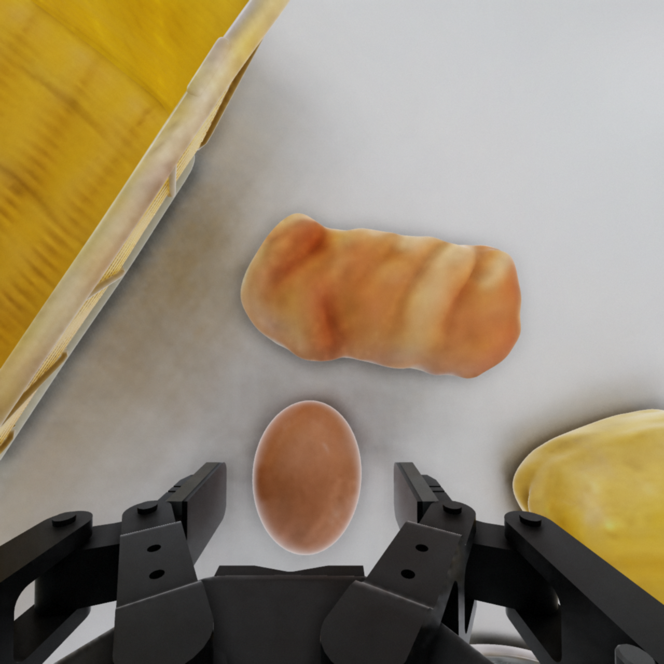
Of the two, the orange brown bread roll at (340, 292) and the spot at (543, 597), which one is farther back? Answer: the orange brown bread roll at (340, 292)
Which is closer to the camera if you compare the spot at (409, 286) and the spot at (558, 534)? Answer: the spot at (558, 534)
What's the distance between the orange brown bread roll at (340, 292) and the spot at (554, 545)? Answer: 9.5 centimetres
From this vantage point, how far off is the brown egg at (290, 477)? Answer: 12.3 centimetres
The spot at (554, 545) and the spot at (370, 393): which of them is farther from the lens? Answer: the spot at (370, 393)
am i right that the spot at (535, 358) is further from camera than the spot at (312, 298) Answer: yes
